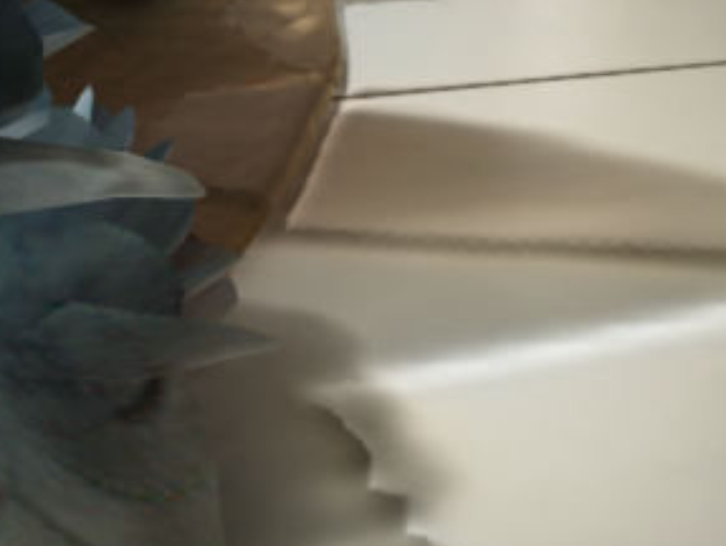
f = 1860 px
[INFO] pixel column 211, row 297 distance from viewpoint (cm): 28
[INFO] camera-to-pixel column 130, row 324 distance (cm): 24
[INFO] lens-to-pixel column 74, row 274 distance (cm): 24
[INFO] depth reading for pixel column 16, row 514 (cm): 21
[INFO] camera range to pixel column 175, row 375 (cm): 27
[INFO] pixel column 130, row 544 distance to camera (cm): 23
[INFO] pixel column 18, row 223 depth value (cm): 24
